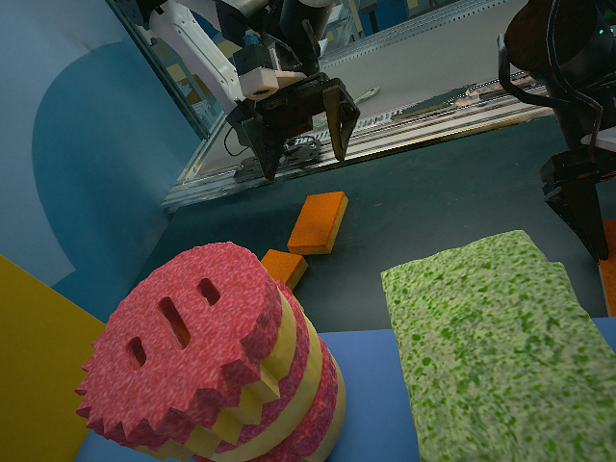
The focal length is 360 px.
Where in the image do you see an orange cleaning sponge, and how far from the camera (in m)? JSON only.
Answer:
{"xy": [319, 240], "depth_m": 0.533}

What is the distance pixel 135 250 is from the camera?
802 millimetres

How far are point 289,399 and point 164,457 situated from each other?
0.204 ft

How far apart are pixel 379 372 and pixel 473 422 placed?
0.378 ft

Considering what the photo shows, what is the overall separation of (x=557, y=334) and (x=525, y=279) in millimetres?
25

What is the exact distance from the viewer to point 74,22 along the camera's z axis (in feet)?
2.469

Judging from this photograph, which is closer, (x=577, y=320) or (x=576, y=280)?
(x=577, y=320)

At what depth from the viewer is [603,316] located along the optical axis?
33.2 centimetres

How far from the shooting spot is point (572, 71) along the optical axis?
0.281m

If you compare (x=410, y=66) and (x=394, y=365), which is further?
(x=410, y=66)

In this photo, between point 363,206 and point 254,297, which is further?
point 363,206

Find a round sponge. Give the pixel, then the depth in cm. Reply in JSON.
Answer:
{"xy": [215, 372], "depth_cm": 14.5}

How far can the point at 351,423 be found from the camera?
21.9 centimetres

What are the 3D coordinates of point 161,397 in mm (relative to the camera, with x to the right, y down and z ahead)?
(-59, 67, 148)

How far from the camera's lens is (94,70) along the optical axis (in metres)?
0.779

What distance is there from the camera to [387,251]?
49.1cm

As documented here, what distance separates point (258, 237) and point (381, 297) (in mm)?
268

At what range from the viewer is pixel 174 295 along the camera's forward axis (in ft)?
0.627

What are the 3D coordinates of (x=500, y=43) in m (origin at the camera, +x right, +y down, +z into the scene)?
(0.156, -0.152, 0.295)
